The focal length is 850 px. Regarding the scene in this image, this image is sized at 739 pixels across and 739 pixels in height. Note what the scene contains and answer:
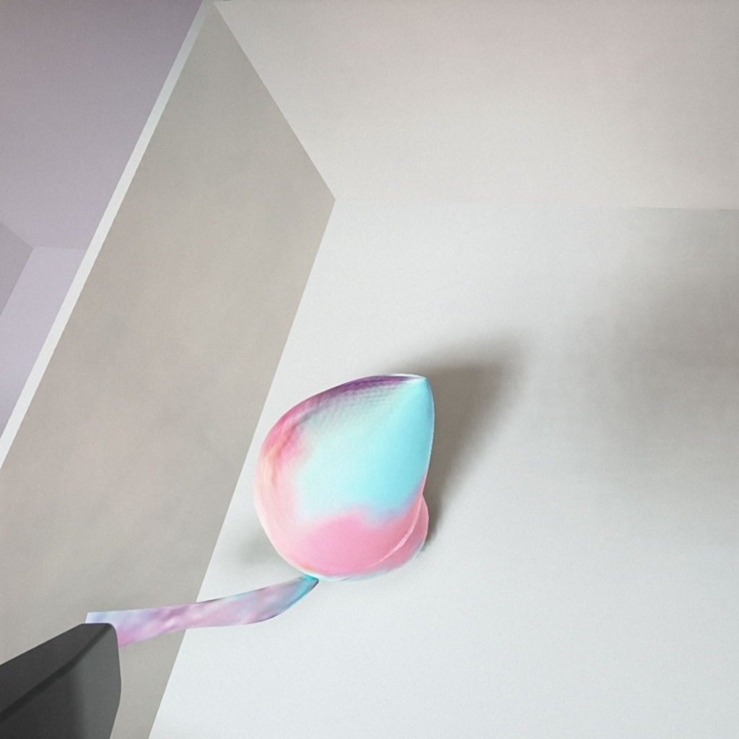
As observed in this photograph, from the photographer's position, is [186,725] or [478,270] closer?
[186,725]

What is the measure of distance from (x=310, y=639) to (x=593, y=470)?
14.6 cm

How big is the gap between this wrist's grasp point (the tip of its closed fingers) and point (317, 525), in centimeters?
21.0

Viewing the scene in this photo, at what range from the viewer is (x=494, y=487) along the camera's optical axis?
0.384 meters

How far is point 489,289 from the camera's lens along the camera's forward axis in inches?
16.98

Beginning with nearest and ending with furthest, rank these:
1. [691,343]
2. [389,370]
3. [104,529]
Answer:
[104,529], [691,343], [389,370]

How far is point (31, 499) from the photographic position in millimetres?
311

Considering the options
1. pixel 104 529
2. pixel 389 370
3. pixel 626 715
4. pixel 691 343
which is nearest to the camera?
pixel 626 715

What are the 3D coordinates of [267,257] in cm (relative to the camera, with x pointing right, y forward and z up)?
(-5.2, 43.5, 5.7)

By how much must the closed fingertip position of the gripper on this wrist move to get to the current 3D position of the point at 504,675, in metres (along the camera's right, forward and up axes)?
(0.043, 0.240, -0.089)

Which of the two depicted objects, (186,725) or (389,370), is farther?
(389,370)

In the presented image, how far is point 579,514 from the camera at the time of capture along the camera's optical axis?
36.6 cm

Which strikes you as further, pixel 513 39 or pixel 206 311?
pixel 206 311

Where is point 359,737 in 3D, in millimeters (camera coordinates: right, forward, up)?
(-4, 357, -154)

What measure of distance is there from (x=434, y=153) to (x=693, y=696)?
10.66 inches

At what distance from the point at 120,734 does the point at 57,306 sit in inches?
37.78

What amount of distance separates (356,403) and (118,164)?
31.44 inches

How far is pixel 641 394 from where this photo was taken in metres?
0.380

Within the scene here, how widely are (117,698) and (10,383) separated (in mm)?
1188

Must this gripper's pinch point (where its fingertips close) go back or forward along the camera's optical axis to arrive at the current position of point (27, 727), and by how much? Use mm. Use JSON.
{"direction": "back", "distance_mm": 26}

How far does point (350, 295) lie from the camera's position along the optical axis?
460 millimetres

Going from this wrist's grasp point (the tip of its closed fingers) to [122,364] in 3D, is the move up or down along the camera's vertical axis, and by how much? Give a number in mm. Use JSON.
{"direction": "up", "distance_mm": 38}

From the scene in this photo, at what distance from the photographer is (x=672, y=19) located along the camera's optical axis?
12.43 inches

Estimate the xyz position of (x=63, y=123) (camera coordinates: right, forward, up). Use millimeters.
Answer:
(-342, 956, 276)

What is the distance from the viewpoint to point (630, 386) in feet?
1.257

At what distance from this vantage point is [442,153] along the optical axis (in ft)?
1.401

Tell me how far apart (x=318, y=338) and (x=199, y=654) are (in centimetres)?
16.9
